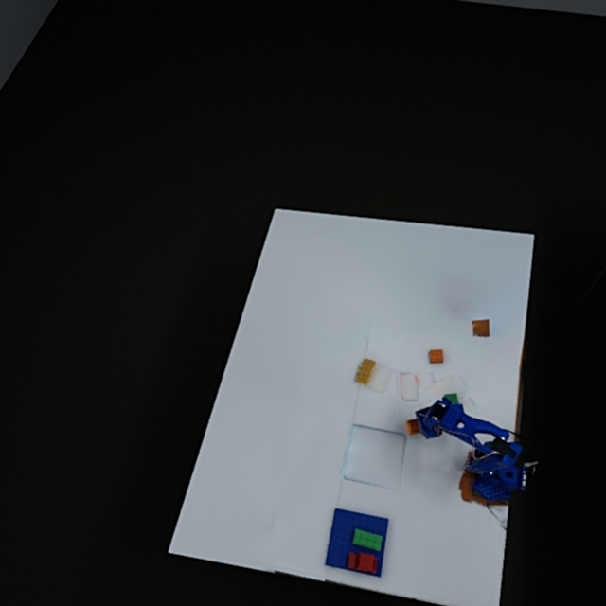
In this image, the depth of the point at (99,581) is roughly 2.1 m.
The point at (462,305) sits 1.7 m from the camera.
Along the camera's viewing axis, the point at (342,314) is 1.7 m out.
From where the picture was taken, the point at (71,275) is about 2.7 m away.
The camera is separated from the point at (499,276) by 1.7 m.
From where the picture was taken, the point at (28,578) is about 2.1 m away.
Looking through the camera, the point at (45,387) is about 2.5 m away.
